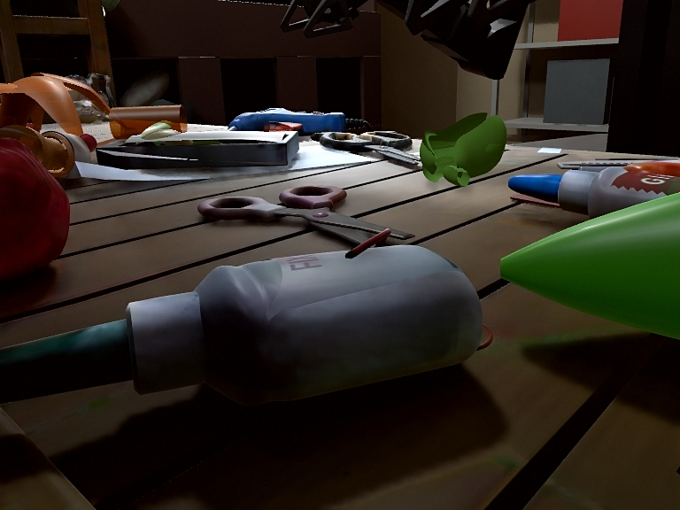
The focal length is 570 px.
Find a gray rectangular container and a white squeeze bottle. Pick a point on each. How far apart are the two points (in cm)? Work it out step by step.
Gray rectangular container: pixel (223, 156), depth ≈ 42.1 cm
White squeeze bottle: pixel (312, 307), depth ≈ 11.5 cm
Gap in the image plane ≈ 11.7 cm
Depth gap = 42.1 − 11.5 = 30.6 cm
Distance = √(gap in the image plane² + depth gap²) = √(11.7² + 30.6²) = 32.8 cm
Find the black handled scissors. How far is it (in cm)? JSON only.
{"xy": [378, 142], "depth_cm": 51.7}
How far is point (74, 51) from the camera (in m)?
1.54
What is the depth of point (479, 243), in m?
0.24
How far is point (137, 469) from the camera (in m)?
0.11
